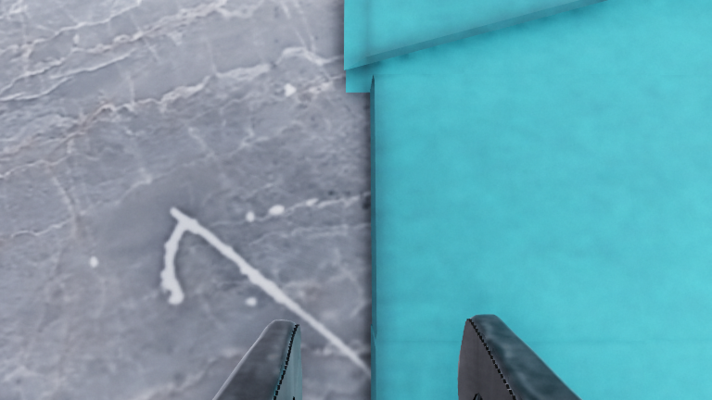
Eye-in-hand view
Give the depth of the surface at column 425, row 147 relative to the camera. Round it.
13 centimetres
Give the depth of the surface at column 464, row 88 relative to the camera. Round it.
14 centimetres
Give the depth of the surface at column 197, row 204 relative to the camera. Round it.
14 centimetres
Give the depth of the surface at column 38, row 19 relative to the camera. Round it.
15 centimetres
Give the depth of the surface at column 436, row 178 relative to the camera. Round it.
13 centimetres
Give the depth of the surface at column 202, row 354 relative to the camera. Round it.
13 centimetres
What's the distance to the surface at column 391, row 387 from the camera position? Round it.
12 centimetres
